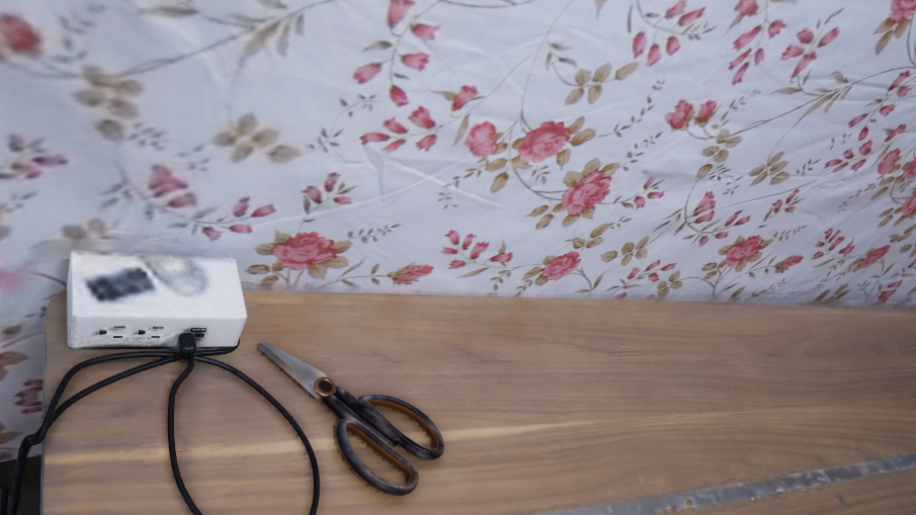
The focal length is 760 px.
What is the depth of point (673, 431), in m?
0.847
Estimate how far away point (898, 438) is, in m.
1.011
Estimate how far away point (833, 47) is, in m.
0.741
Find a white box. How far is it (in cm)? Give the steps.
Pixel: (112, 312)
Edge pixels: (66, 299), (243, 299)
Size in pixels = 243 - 66 = 177 px
True size ≈ 14.1 cm
Depth = focal length × true size / size in pixels = 760 × 14.1 / 177 = 60.5 cm
